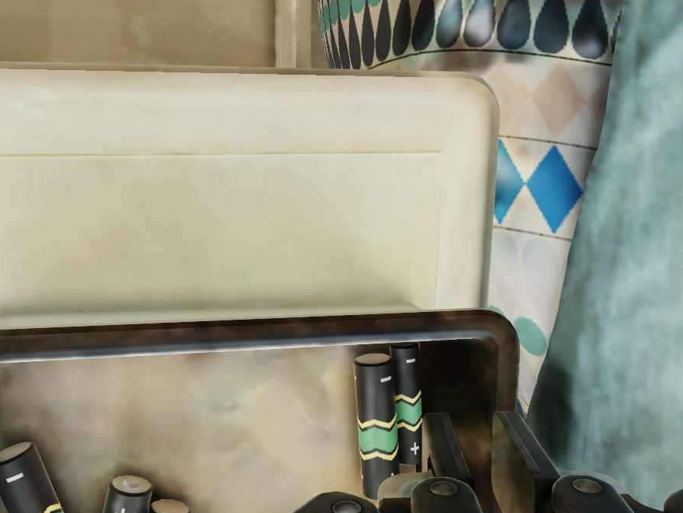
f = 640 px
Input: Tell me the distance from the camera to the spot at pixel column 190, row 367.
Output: The camera is 204 mm from the spot at pixel column 190, row 367.
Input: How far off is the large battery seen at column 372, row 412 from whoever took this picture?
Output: I'd say 207 mm.
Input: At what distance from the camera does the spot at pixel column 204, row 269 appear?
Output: I'd estimate 228 mm.
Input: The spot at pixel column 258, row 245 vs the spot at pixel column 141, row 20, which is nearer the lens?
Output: The spot at pixel column 258, row 245 is nearer.
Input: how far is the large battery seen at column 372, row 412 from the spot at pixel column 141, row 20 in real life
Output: I'd say 261 mm.
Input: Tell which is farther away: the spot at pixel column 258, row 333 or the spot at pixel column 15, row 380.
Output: The spot at pixel column 15, row 380 is further away.
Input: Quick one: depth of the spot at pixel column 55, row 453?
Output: 199 mm.
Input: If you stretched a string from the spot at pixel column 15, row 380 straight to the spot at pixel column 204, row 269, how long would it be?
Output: roughly 68 mm
